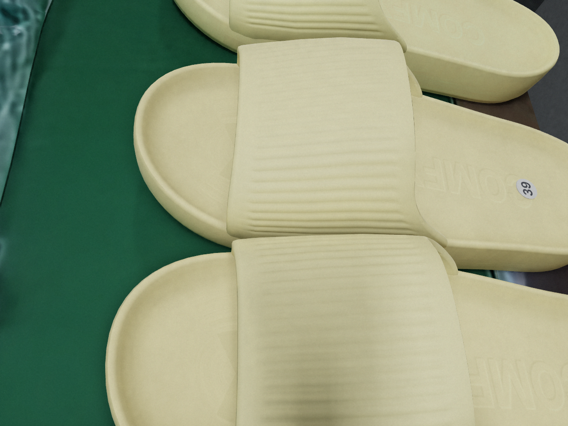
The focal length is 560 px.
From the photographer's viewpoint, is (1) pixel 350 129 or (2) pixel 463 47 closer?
(1) pixel 350 129

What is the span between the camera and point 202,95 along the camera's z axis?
0.277 metres

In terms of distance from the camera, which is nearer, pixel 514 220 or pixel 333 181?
pixel 333 181

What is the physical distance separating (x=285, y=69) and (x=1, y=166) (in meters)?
0.131

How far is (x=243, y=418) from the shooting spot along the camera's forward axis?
0.565ft

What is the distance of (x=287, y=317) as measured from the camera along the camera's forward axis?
7.29 inches

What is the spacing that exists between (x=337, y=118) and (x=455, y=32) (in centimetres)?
17.4

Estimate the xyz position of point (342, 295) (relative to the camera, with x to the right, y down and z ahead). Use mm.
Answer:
(20, 28, 187)

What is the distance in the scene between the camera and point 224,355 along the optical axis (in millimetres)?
218

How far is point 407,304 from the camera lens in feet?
0.598

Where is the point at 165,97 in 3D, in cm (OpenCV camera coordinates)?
(-5.5, -5.4, 26.1)

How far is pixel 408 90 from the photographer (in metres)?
0.228

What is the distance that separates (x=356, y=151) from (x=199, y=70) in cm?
10.0

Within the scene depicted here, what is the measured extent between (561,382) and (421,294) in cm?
11.0

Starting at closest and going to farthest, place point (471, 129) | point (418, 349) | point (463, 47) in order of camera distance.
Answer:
point (418, 349), point (471, 129), point (463, 47)

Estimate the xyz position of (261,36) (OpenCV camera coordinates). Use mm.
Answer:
(-12, -95, 302)

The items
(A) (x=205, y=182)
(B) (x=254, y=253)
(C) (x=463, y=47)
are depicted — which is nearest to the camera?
(B) (x=254, y=253)

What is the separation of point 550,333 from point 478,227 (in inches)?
2.30

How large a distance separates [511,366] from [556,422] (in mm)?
28

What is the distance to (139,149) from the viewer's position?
0.236 m

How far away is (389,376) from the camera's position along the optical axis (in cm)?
17.1

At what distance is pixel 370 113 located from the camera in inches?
8.83

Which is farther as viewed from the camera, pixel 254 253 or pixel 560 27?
pixel 560 27
